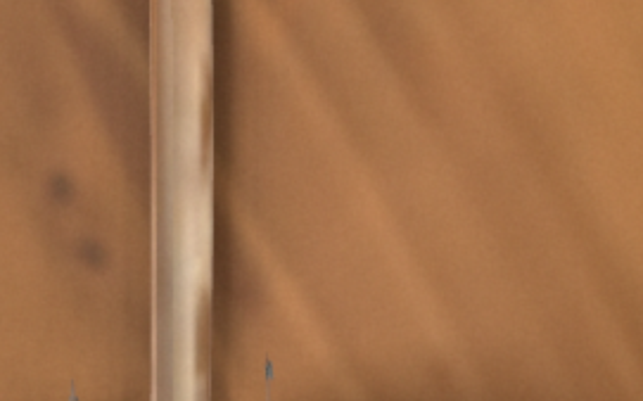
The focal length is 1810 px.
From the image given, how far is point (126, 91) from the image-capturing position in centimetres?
17.6

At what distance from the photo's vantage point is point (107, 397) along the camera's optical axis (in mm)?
182

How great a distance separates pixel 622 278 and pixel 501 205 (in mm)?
14

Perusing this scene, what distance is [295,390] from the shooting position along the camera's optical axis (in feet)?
0.601

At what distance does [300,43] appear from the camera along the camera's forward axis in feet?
0.580

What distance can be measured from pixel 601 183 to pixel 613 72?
1.1 centimetres

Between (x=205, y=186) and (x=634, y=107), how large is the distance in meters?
0.044

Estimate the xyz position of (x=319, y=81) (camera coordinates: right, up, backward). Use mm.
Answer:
(0, 12, -178)

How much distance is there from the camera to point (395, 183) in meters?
0.180

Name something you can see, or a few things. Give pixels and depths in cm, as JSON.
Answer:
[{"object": "wooden skewer", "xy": [183, 221], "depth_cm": 16.8}]

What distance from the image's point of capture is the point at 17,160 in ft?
0.581

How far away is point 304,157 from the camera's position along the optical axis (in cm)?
17.9

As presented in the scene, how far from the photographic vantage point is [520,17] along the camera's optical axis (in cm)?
17.8

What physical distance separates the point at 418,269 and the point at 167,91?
0.033m

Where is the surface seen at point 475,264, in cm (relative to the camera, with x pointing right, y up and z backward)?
(1.5, -0.6, -18.2)
